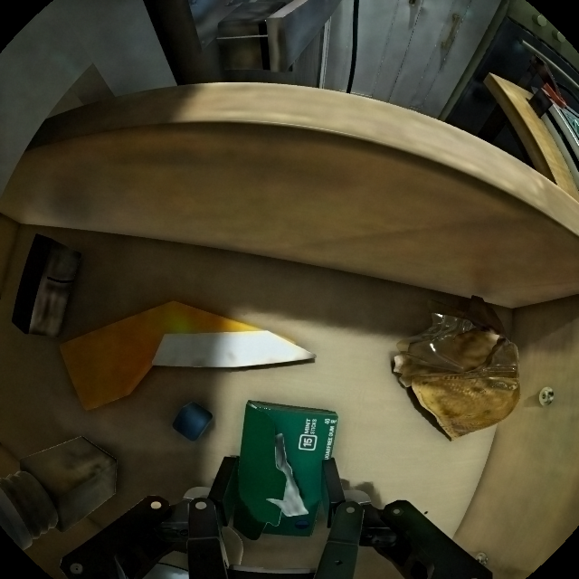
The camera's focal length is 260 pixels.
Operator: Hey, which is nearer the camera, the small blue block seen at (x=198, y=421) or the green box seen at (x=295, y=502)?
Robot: the green box
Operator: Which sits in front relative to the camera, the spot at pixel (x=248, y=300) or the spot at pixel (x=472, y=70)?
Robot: the spot at pixel (x=248, y=300)
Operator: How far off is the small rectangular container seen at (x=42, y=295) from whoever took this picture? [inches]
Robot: approximately 4.8 inches
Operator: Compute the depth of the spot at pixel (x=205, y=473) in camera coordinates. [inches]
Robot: approximately 5.0 inches
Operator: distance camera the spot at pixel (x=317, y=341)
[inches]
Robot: approximately 5.6 inches
